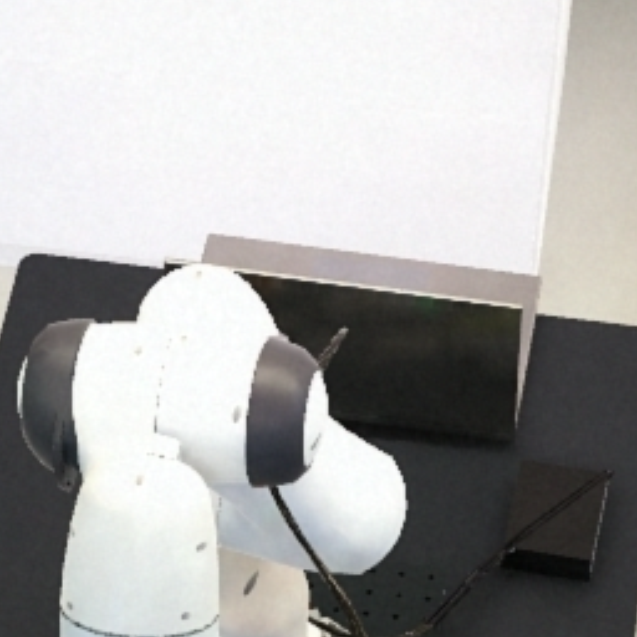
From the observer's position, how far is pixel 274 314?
14.610 ft

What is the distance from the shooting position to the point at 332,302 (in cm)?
442.2

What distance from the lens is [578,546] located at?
4439 millimetres

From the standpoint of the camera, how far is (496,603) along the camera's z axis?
4427 mm

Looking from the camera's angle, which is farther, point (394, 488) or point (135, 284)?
point (135, 284)

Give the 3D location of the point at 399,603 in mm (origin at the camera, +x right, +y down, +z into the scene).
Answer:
(69, 243, 4405)

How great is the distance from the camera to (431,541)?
14.695 ft

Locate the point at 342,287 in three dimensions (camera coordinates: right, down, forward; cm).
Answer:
(2.0, -2.7, 439.9)

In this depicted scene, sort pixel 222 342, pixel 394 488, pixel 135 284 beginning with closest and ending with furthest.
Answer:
pixel 222 342
pixel 394 488
pixel 135 284

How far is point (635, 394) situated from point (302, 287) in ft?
1.246

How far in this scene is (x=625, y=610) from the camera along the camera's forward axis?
4427mm

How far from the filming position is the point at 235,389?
357.5 centimetres

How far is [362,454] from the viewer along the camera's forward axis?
3.897 meters

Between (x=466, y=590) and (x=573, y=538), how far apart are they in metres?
0.126

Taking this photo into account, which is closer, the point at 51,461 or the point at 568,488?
the point at 51,461

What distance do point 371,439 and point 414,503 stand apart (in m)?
0.087

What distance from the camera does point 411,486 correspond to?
452.7 cm

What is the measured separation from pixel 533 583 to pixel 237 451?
90.9 centimetres

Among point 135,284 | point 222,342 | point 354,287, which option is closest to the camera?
point 222,342

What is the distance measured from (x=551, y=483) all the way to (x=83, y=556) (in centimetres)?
101.3

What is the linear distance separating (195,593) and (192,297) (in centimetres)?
24.2

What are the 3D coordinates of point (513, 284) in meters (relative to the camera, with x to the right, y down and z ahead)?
(0.178, -0.031, 4.703)

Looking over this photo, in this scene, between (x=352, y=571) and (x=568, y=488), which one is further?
(x=568, y=488)
